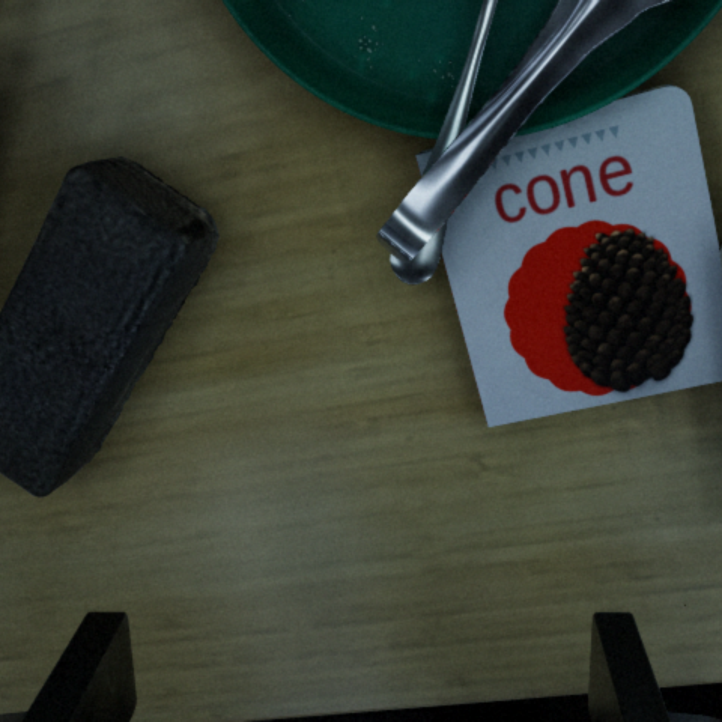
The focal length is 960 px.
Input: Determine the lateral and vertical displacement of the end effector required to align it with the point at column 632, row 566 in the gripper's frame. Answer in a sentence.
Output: It's 3.6 in right and 2.9 in down in the gripper's frame.
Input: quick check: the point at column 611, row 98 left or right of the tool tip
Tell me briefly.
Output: Right, no doubt.
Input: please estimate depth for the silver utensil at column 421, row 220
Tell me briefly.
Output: That's 11.6 in.
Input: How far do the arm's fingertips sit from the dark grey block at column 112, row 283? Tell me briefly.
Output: Approximately 7.3 in.
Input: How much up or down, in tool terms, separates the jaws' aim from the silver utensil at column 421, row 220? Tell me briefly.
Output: Move 2.4 in up.
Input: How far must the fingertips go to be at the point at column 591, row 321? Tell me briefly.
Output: The point at column 591, row 321 is 6.4 in away.
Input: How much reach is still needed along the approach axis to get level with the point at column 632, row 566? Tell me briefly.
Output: Something like 6.2 in.
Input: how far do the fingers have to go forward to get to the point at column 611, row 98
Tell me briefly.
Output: 5.3 in from the fingertips.
